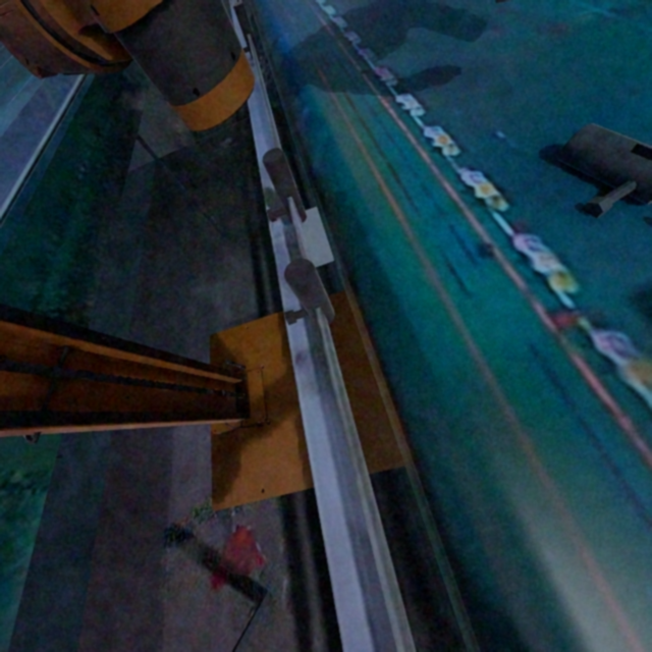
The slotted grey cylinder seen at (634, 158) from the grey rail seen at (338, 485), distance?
0.283 m.

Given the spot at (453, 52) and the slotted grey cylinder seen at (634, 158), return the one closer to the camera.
The slotted grey cylinder seen at (634, 158).

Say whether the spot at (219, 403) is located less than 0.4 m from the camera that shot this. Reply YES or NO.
NO.

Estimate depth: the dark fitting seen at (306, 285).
0.129 m.

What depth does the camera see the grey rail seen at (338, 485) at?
0.140 m.

